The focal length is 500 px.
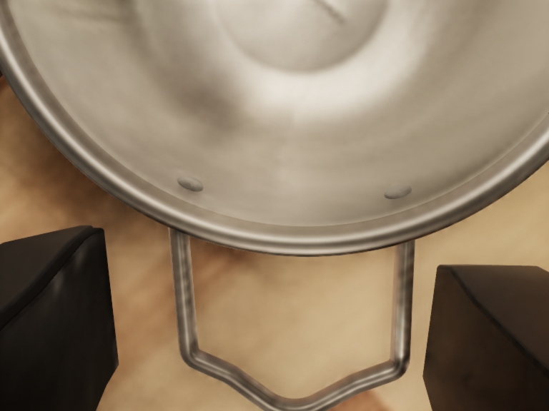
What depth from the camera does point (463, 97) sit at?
9.1 centimetres

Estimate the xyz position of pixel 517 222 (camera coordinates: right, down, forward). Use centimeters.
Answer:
(5.0, 0.3, 10.3)

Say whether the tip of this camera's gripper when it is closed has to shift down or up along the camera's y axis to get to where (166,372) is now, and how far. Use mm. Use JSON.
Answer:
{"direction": "down", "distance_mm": 18}

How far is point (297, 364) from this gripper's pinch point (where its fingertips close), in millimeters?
37

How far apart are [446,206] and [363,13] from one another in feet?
0.155

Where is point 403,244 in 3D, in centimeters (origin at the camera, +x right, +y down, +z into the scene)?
(1.9, 0.6, 7.5)

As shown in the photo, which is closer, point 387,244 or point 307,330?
point 387,244

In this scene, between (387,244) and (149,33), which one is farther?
(149,33)

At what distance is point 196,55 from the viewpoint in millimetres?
99

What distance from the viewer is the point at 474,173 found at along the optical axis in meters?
0.075

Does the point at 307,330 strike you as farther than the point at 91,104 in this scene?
Yes

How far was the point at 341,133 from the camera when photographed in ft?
0.320

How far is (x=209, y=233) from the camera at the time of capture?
0.073 metres

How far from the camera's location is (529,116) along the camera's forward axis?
76 mm

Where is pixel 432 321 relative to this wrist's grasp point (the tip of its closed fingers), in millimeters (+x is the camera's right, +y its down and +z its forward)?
(23, -1, -1)

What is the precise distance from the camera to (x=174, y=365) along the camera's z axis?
106 millimetres

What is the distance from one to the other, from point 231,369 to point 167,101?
0.164ft

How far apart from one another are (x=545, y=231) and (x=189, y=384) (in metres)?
0.081

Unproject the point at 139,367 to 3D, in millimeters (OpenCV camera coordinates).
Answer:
(-29, 34, 107)

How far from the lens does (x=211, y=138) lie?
0.095 m

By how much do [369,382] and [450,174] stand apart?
0.113 ft

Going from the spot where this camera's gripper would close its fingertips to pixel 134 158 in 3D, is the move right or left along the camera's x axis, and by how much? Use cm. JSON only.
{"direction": "left", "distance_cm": 2.2}

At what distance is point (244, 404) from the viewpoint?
107mm

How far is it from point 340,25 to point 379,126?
0.022m

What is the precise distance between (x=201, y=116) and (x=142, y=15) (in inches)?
0.88
